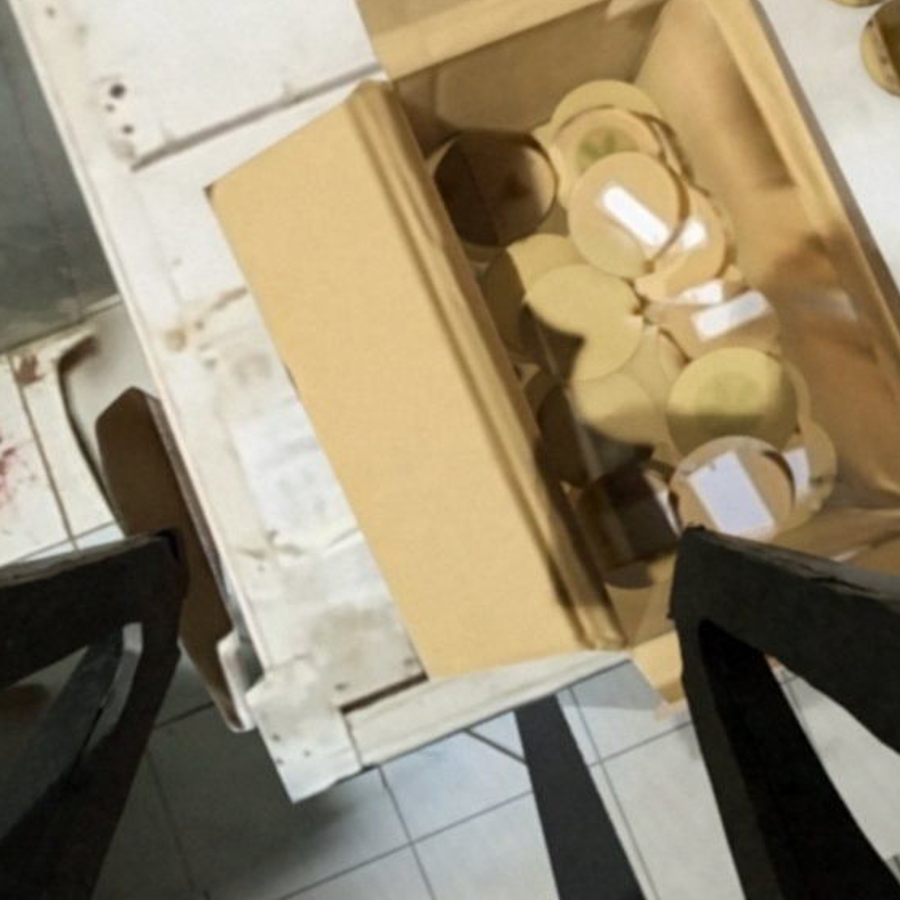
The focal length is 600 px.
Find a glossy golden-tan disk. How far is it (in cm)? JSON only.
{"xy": [640, 223], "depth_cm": 26.4}
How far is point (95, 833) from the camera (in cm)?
6.5
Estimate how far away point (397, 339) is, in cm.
23.2
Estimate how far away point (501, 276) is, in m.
0.275
